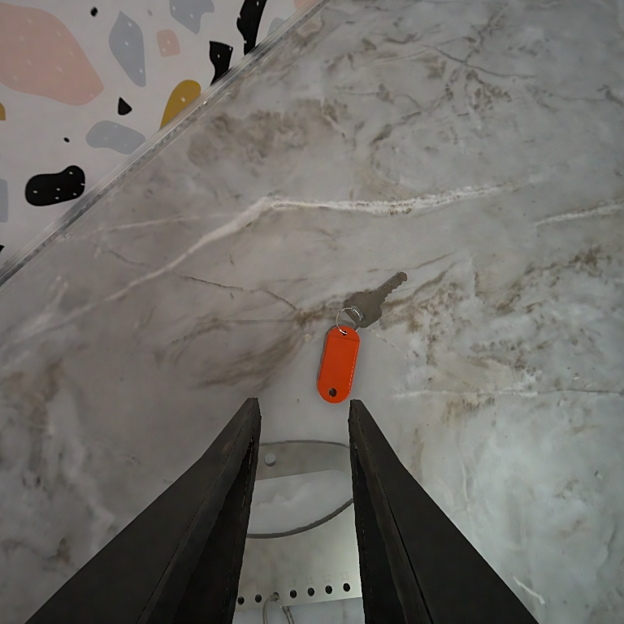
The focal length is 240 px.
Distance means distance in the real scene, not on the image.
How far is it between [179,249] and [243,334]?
3.43 inches

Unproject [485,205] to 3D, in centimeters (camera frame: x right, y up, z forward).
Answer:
(12.8, 7.9, 17.9)

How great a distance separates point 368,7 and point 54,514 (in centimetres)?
47.9

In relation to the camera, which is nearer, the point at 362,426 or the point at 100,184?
the point at 362,426

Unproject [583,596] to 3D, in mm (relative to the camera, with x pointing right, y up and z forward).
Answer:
(144, -151, 128)

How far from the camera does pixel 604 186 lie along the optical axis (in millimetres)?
175

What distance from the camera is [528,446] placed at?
0.472 ft

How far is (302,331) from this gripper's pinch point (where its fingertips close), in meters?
0.08

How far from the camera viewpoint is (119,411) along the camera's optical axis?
0.544ft

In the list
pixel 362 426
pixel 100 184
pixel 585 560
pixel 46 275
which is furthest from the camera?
pixel 100 184

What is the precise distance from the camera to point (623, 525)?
5.23 inches

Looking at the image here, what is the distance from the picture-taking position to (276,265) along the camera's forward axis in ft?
0.59

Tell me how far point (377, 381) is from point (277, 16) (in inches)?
14.96

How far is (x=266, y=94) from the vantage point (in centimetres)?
21.6

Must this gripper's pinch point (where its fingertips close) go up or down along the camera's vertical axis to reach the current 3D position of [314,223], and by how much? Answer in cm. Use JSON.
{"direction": "up", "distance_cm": 10.7}

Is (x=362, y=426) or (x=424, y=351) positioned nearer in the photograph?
(x=362, y=426)

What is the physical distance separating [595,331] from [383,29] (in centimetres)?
30.4

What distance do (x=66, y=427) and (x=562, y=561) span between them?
1.025ft

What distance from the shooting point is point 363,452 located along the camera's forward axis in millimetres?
68

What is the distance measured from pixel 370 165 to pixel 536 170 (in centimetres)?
12.4

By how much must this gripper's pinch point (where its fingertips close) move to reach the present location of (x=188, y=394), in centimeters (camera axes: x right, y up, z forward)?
(-8.1, -1.8, 6.9)

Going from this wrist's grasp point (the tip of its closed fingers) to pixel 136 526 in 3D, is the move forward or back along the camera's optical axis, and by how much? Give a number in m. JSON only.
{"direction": "back", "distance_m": 0.050}

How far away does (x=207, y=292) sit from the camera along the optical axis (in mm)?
180

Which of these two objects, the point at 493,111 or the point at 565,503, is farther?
the point at 493,111

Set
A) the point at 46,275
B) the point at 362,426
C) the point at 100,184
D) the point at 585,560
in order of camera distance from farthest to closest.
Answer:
the point at 100,184, the point at 46,275, the point at 585,560, the point at 362,426

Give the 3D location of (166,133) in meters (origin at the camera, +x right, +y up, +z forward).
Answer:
(-0.139, 0.170, 0.230)

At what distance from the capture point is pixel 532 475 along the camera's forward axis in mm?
141
